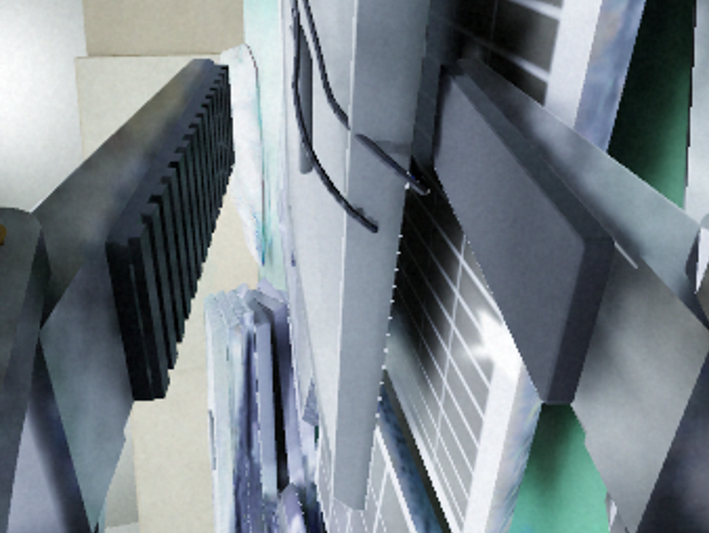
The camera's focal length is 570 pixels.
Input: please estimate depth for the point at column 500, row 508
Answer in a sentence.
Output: The estimated depth of the point at column 500, row 508 from the camera is 15.6 centimetres.
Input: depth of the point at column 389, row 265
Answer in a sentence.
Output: From the lens, the point at column 389, row 265 is about 12.7 centimetres away.
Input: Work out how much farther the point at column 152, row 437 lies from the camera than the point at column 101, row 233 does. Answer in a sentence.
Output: The depth of the point at column 152, row 437 minus the depth of the point at column 101, row 233 comes out to 163.8 centimetres.
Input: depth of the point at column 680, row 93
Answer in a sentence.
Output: In this image, the depth of the point at column 680, row 93 is roughly 11.3 centimetres.
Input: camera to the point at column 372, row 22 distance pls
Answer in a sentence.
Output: Relative to the camera, the point at column 372, row 22 sits at a depth of 8.9 centimetres.
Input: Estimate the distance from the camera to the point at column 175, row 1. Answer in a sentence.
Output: From where the picture was taken, the point at column 175, row 1 is about 137.2 centimetres away.
